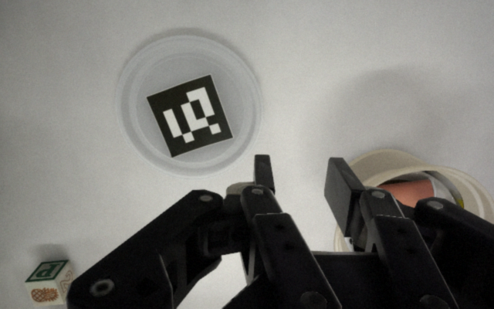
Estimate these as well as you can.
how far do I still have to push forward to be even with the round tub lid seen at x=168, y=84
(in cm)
12.2cm.
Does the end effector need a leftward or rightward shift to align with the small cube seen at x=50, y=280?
Left.
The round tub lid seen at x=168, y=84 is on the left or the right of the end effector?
Left.
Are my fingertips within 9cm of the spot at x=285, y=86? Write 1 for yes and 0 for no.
0
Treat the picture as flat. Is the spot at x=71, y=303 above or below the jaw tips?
Below.
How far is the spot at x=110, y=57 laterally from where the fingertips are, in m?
0.131m to the left.
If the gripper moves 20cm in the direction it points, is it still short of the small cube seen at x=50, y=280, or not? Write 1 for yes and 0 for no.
0
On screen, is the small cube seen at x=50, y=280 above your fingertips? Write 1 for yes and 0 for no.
0.
